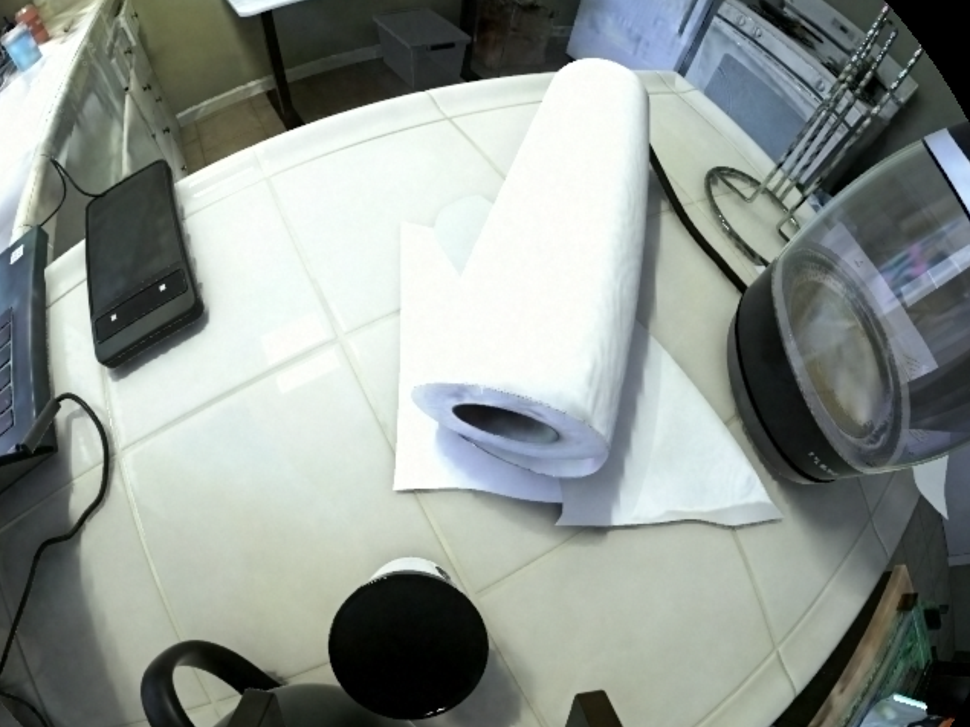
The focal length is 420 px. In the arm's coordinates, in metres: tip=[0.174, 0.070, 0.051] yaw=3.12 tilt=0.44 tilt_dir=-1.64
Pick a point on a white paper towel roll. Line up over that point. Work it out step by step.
White paper towel roll: pixel (544, 335)
Where the gripper would land: (425, 686)
Gap right in the image: about 0.043 m
Gap up in the image: about 0.111 m
Image right, in the arm's axes = (cos(yaw), sin(yaw)) = (cos(3.12), sin(3.12)) = (-1.000, 0.022)
Image up, in the arm's axes = (-sin(yaw), cos(yaw)) = (-0.022, -1.000)
Move = gap right * image right + gap up * image up = 0.043 * (-1.000, 0.022) + 0.111 * (-0.022, -1.000) = (-0.045, -0.110) m
Goal = tip + move = (0.174, 0.070) + (-0.045, -0.110) = (0.129, -0.040) m
Distance to move = sqrt((-0.045)^2 + (-0.110)^2) = 0.119 m
Already lined up (within 0.02 m)? 0.119 >= 0.02, so no
